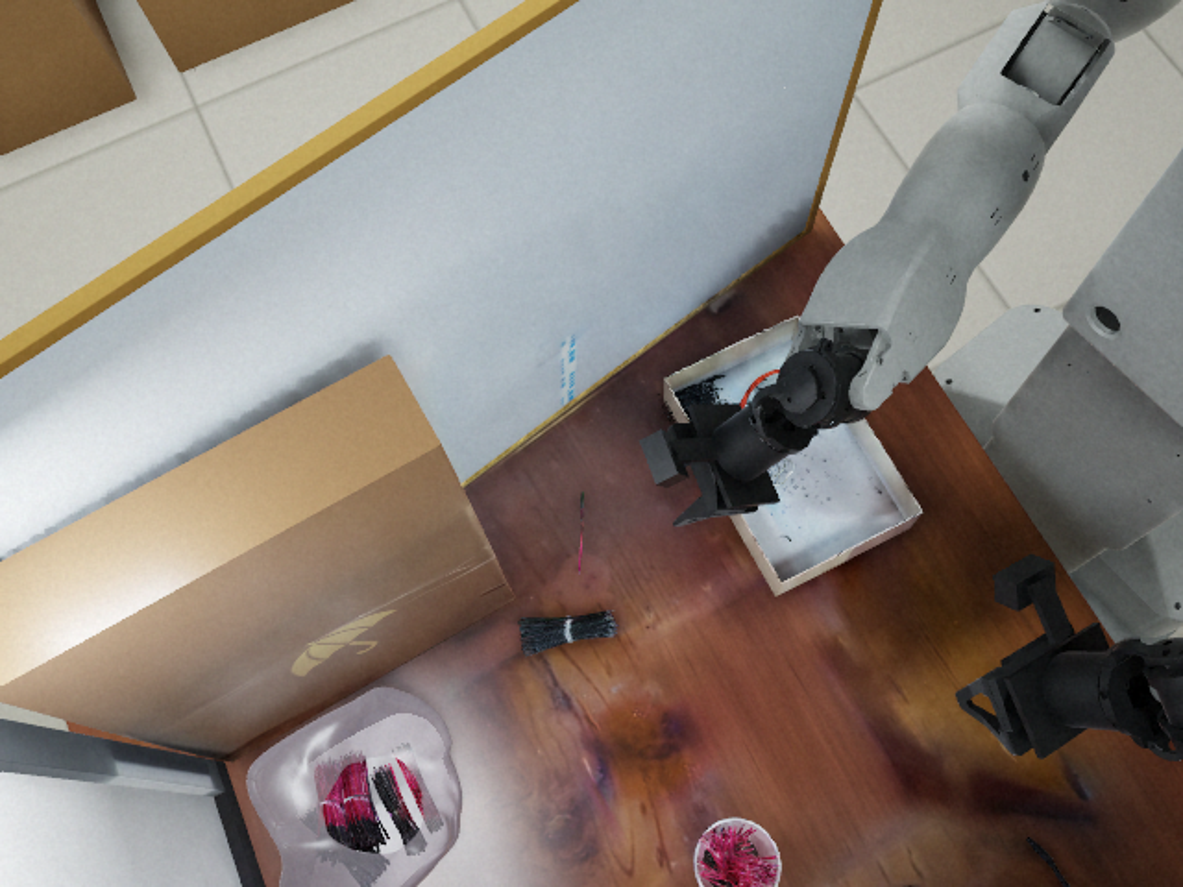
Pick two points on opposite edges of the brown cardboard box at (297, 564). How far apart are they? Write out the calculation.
Physical size ≈ 31.6 cm
Edge pixels: (27, 709), (458, 479)
Apparent size = √((458 − 27)² + (709 − 479)²) = 489 px
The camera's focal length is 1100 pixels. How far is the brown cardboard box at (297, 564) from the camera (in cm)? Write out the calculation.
Distance = focal length × physical size ÷ apparent size = 1100 × 31.6 ÷ 489 = 71.1 cm
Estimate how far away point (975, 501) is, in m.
1.134
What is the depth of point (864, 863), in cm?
101.7
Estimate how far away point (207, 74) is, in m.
2.313
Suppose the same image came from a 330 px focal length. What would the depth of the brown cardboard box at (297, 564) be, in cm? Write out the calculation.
Distance = focal length × physical size ÷ apparent size = 330 × 31.6 ÷ 489 = 21.3 cm
